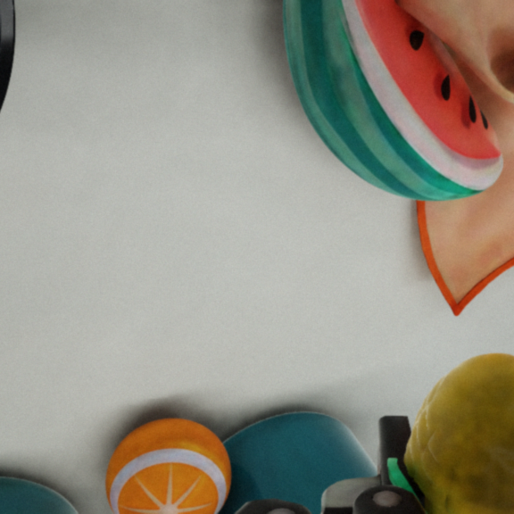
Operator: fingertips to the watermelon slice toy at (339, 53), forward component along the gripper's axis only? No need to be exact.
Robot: 9 centimetres.
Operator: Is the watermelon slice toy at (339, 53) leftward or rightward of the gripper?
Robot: Left.
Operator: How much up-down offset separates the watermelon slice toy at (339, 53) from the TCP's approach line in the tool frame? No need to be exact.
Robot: Up 10 centimetres.
